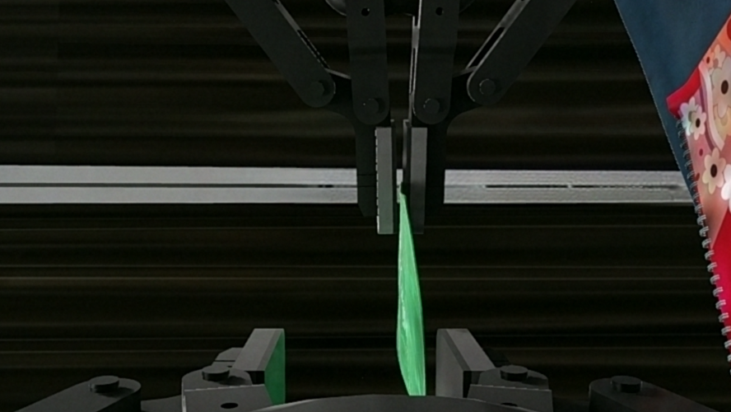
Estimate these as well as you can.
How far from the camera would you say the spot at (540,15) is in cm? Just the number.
23.9

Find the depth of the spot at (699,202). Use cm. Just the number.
50.8

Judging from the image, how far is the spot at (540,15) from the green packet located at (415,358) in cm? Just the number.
11.6

